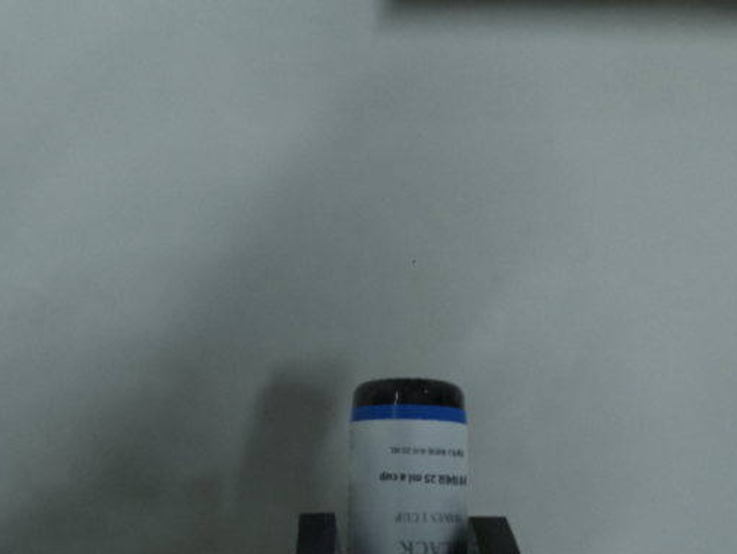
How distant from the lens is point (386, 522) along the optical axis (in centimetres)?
15.9

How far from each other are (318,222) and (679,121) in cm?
11.4

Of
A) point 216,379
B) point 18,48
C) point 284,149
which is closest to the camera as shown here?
point 18,48

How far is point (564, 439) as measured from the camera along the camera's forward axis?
11.53 inches

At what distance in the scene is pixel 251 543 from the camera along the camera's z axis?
0.895 ft

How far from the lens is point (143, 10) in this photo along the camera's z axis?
0.662 feet

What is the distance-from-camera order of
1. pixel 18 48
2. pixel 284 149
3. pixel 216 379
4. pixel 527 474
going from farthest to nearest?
1. pixel 527 474
2. pixel 216 379
3. pixel 284 149
4. pixel 18 48

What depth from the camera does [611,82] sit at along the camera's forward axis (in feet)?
0.802

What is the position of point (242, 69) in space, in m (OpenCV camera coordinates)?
(-0.032, -0.053, 0.214)

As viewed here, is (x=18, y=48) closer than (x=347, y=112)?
Yes

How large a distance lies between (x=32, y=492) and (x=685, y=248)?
21.3cm

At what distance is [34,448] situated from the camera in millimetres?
239

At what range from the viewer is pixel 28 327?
22.4cm

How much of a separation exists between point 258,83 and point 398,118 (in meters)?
0.040

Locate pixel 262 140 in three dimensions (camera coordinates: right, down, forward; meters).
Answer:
(-0.028, -0.036, 0.222)

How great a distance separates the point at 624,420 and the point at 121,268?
0.178 metres

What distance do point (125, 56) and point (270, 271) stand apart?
0.228ft

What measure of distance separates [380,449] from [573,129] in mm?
127

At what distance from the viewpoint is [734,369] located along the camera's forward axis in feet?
0.992

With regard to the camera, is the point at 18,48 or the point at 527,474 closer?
the point at 18,48

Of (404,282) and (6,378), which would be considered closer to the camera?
(6,378)

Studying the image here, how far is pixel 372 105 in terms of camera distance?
0.745 ft

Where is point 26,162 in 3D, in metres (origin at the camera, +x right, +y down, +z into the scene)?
(-0.084, -0.028, 0.208)
